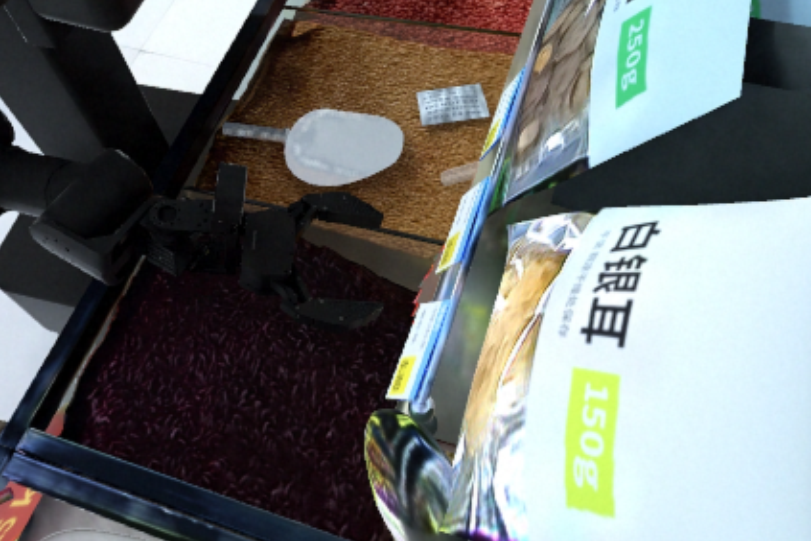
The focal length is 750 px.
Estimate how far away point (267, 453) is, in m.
0.957
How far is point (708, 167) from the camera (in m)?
0.436
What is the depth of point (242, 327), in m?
1.002
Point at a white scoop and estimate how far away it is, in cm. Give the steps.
Pixel: (347, 141)
Edge pixels: (312, 111), (312, 183)
Size in the image = 183 - 111 = 72 px
True size: about 10.8 cm
Depth = focal length * true size / size in the image = 750 * 10.8 / 72 = 112.5 cm
